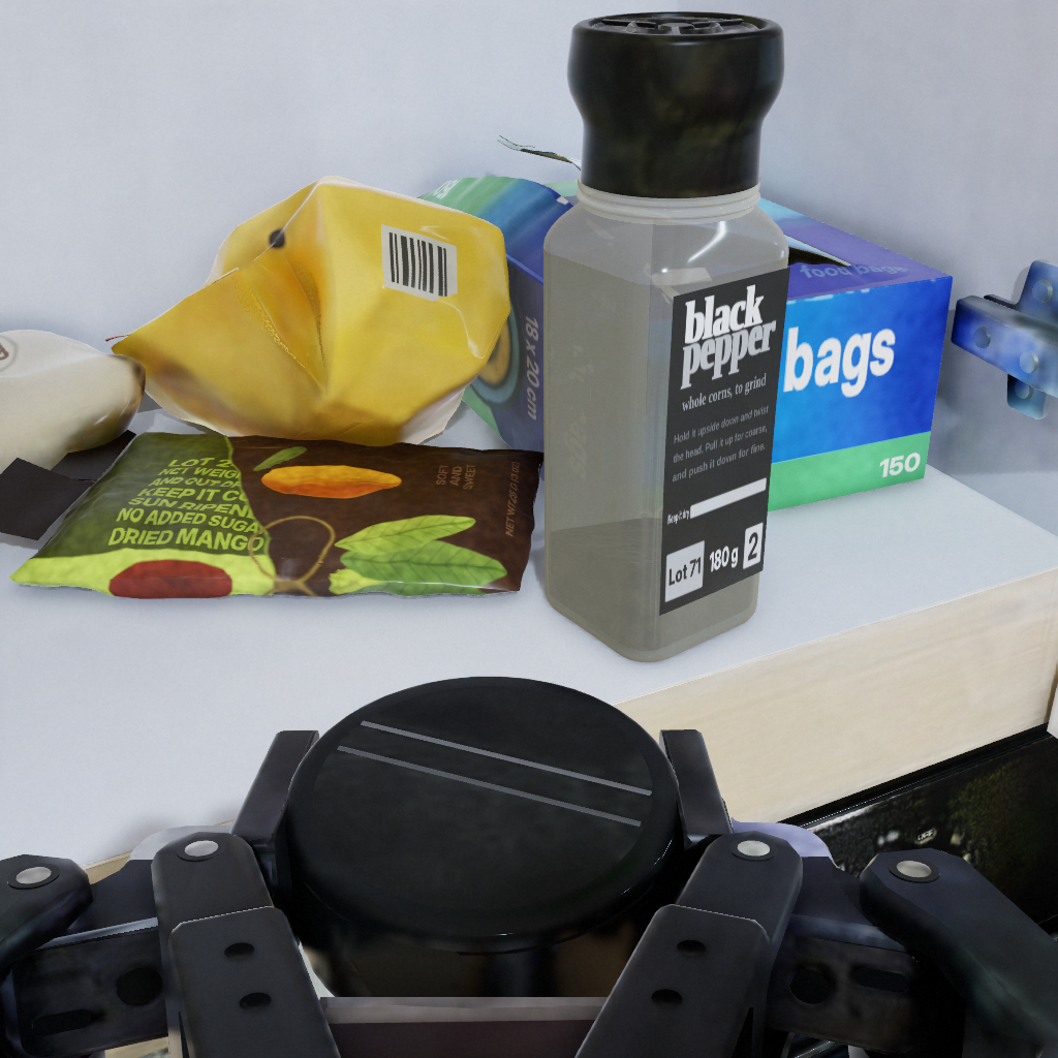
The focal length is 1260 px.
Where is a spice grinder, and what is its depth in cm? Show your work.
Pixel: (678, 484)
Opposite edges: (655, 662), (668, 198)
Size in pixels = √((668 - 655)² + (662 - 198)²) = 464 px
Actual size ≈ 13.1 cm
Distance from the camera = focal length · actual size / size in pixels = 1260 · 13.1 / 464 = 35.6 cm
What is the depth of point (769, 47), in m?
0.303
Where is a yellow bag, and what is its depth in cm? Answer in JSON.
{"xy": [367, 348], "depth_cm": 42.7}
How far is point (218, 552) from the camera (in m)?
0.404
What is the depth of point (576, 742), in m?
0.182
